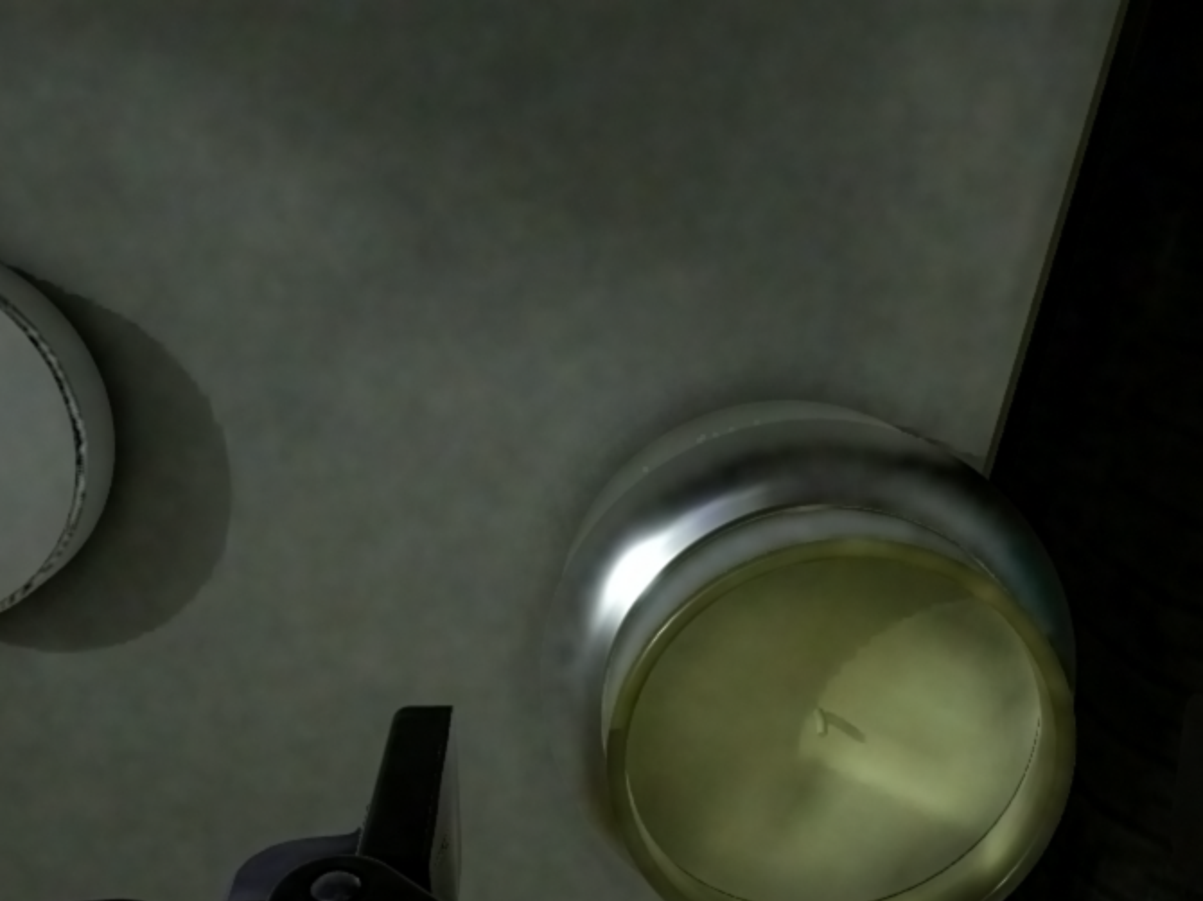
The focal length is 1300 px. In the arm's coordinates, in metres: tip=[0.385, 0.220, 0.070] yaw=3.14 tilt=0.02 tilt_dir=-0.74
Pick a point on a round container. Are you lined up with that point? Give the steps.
Round container: at (717, 697)
Going straight down, the gripper lands at: (783, 681)
Gap right in the picture ≈ -0.009 m
Gap up in the picture ≈ -0.002 m
Picture right, in the arm's axes = (cos(yaw), sin(yaw)) = (cos(3.14), sin(3.14)) = (-1.000, 0.002)
Picture up, in the arm's axes = (-sin(yaw), cos(yaw)) = (-0.002, -1.000)
Move = gap right · picture right + gap up · picture up = -0.009 · (-1.000, 0.002) + (-0.002) · (-0.002, -1.000) = (0.009, 0.002) m
Target = tip + move = (0.385, 0.220) + (0.009, 0.002) = (0.394, 0.222) m
Length of the move = √(0.009² + 0.002²) = 0.009 m
Lined up (within 0.02 m)? 0.009 < 0.02, so yes
